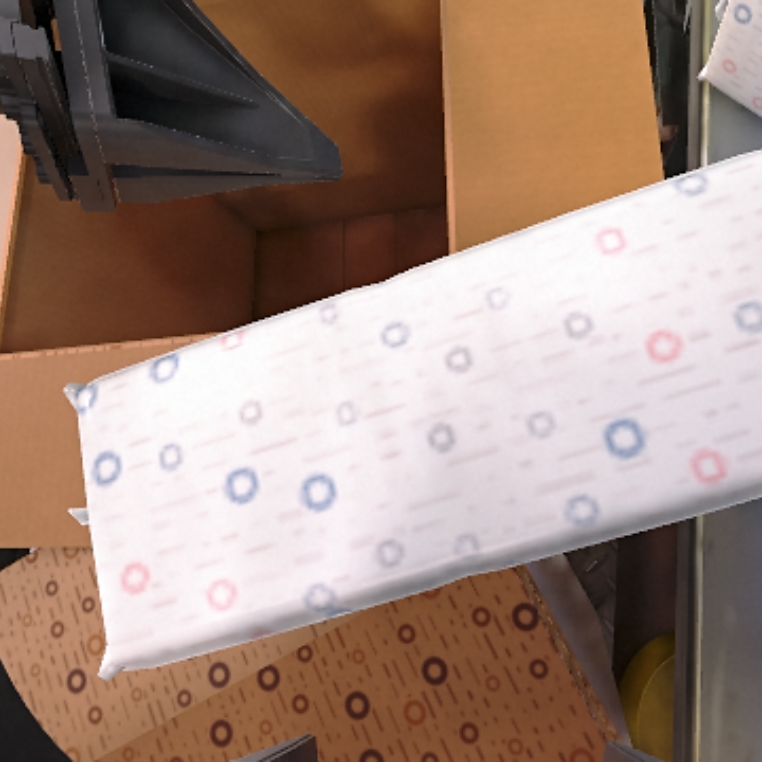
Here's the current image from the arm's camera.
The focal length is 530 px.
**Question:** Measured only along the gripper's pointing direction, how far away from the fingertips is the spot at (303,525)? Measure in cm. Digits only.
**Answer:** 1.4

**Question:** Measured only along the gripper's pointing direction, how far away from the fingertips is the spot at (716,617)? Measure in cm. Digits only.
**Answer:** 11.6

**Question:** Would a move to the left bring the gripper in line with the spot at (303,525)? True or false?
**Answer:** true

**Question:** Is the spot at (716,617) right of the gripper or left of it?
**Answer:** right

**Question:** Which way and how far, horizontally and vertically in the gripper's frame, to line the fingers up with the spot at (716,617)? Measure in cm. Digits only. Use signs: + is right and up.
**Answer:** [12.5, -5.2]

